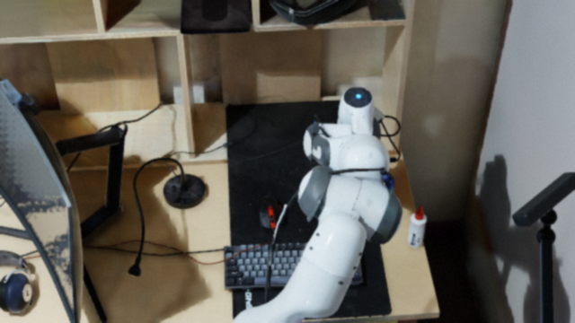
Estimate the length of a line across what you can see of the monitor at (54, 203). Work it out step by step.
Physical size: about 30.2 cm
Edges: (7, 203), (121, 203)
Size in pixels = 121 - 7 = 114 px
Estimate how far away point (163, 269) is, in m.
2.521
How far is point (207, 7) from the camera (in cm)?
249.5
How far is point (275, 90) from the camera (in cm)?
291.9
